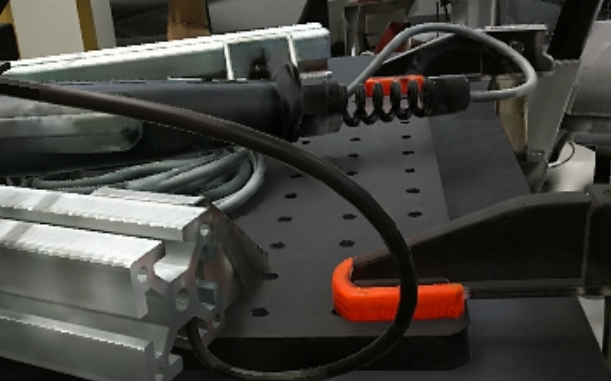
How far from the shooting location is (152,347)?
0.21 metres

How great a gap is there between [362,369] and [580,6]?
1041 millimetres

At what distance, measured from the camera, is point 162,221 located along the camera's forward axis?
222 millimetres

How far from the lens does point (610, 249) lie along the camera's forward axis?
0.23m

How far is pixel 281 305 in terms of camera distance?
0.831 ft

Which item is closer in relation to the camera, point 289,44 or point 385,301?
point 385,301

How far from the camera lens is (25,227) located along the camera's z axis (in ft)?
0.74

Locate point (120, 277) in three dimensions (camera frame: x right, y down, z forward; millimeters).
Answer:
(-46, 22, 199)

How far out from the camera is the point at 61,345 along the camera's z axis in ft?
0.72

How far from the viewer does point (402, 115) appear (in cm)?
38.3

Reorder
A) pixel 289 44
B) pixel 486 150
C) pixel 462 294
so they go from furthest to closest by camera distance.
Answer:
pixel 289 44, pixel 486 150, pixel 462 294

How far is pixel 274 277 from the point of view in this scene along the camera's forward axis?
0.907 ft

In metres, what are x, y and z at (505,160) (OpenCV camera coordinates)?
(0.096, -0.014, 0.402)

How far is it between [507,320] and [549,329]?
0.042 ft

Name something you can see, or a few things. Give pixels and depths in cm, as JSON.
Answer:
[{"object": "brown block", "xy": [194, 23], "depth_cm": 73.8}]

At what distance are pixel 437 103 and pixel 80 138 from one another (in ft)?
0.53

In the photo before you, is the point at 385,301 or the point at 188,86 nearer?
the point at 385,301

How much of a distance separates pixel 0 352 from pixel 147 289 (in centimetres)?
6.2
